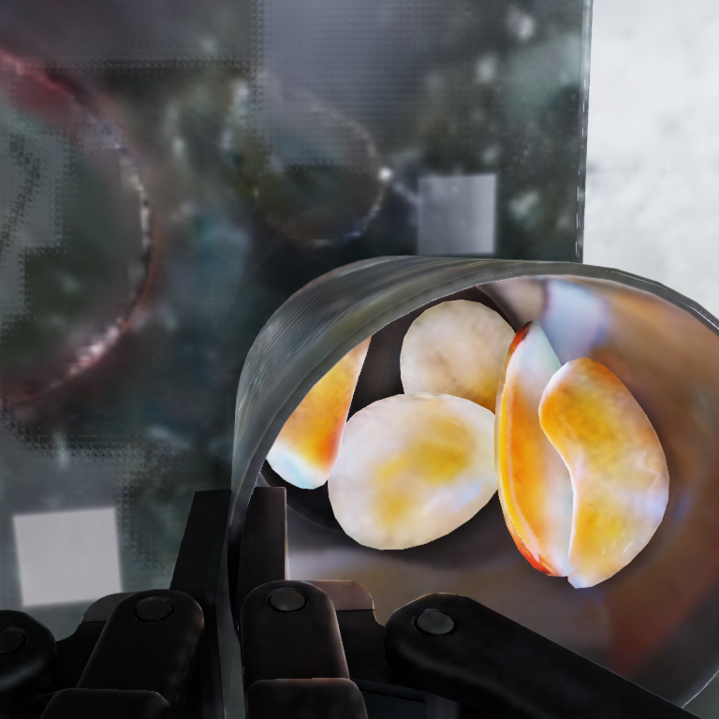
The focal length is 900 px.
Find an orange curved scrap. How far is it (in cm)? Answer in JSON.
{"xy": [579, 424], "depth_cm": 18.9}
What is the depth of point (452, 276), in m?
0.14
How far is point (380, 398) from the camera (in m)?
0.23
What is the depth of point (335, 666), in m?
0.10
